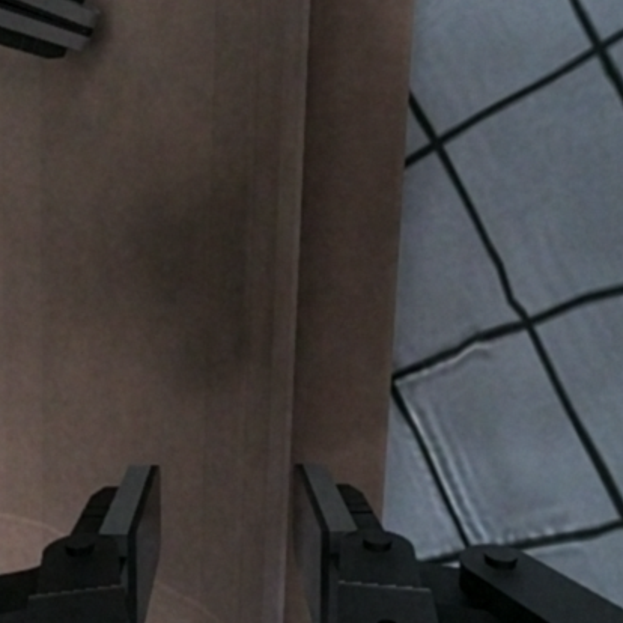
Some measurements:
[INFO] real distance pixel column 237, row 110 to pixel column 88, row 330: 10.0 cm.
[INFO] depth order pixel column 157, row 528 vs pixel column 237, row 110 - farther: Pixel column 237, row 110.
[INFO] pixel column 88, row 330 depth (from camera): 23.2 cm.
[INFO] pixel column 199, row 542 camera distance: 21.3 cm.
